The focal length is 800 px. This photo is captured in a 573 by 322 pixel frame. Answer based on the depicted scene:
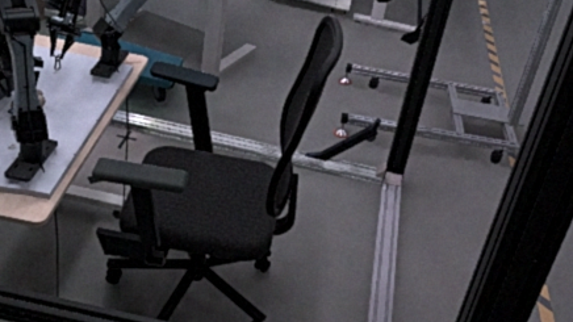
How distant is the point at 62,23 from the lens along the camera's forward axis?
2423 mm

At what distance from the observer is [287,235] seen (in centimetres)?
313.9

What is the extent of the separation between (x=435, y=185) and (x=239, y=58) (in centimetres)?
130.3

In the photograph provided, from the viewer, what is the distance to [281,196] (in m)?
2.40

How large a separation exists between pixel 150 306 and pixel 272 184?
0.75 m

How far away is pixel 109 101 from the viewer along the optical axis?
2.55 m

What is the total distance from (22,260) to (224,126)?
1235 mm

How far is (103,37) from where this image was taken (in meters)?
2.62

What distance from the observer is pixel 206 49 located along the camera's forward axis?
3.99m

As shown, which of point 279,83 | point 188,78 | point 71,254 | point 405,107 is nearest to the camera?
point 188,78

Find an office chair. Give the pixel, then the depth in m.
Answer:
(220, 191), 2.569 m

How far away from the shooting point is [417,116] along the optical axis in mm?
3326

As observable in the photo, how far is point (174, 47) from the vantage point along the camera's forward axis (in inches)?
170.78

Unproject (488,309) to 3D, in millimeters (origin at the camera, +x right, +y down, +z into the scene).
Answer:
(291, 214, 1148)

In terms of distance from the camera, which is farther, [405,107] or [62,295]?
[405,107]

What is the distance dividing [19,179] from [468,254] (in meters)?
1.83

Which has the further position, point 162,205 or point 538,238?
point 162,205

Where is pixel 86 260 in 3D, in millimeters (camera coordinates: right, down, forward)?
(-706, 353, 2852)
